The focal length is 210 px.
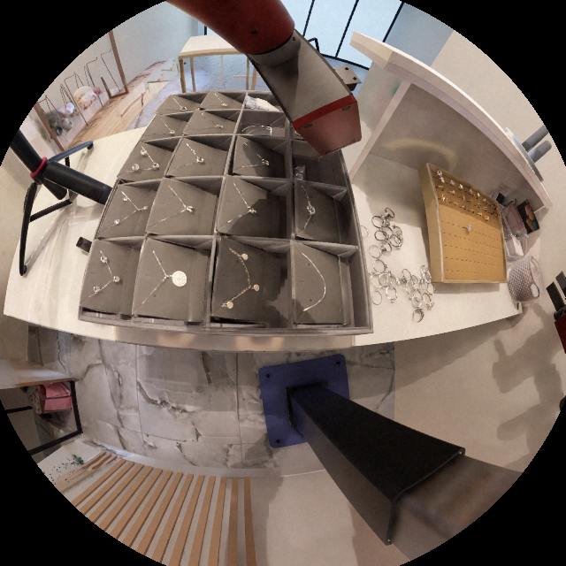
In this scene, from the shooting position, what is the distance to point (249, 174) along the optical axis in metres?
0.190

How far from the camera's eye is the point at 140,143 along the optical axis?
17.7cm

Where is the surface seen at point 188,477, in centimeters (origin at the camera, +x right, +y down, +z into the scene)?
(-41.8, 86.1, 58.4)

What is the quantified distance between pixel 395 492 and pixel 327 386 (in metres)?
0.758

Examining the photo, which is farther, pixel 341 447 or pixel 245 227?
pixel 341 447

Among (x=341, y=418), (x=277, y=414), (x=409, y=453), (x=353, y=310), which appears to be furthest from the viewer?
(x=277, y=414)

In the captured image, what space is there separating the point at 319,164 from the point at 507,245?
22.19 inches

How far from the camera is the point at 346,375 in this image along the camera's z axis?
3.033 feet

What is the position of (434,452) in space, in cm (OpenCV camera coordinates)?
(25.4, 28.4, 20.5)

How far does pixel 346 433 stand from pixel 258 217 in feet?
1.570

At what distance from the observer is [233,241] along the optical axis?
0.544 ft

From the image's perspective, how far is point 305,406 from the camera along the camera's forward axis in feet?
2.074

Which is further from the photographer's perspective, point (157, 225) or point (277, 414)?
point (277, 414)

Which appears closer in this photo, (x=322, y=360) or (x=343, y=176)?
(x=343, y=176)

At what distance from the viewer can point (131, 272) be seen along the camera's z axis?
15.8 centimetres

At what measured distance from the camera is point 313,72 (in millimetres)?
84

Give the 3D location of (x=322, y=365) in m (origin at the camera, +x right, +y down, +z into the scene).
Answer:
(0.184, 0.386, 0.922)

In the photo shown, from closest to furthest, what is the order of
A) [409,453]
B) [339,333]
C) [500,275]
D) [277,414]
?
[339,333]
[409,453]
[500,275]
[277,414]

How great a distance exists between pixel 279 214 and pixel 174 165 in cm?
12.4

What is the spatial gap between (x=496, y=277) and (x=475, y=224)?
13.8cm

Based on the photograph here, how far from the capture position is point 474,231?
27.8 cm

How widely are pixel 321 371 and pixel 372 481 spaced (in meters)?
0.718

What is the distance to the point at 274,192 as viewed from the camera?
0.208 m
